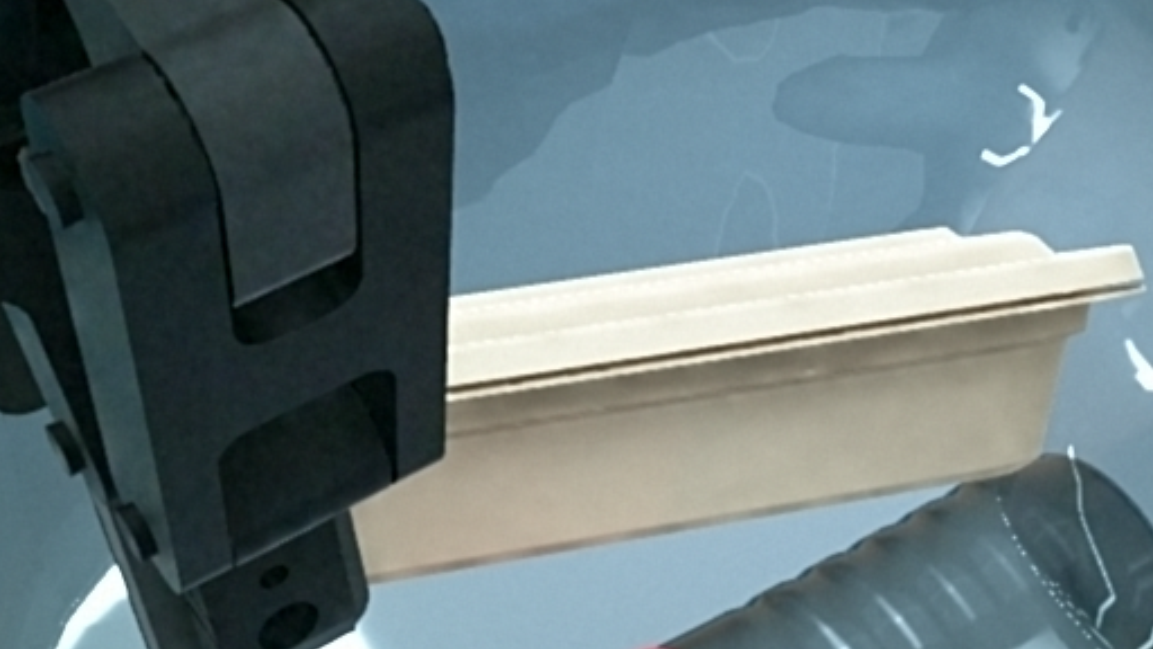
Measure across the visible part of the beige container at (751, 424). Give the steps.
Real size ≈ 4.7 cm
Edge pixels: (723, 259), (767, 515)
Size in the image = √((767 − 723)² + (515 − 259)²) = 260 px
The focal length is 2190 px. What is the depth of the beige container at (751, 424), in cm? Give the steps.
Distance = focal length × real size ÷ size in the image = 2190 × 4.7 ÷ 260 = 39.6 cm
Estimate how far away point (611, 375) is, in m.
0.359
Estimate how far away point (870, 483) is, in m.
0.391
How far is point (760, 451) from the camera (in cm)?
38.3
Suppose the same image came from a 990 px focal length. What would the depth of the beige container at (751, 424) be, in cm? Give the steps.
Distance = focal length × real size ÷ size in the image = 990 × 4.7 ÷ 260 = 17.9 cm
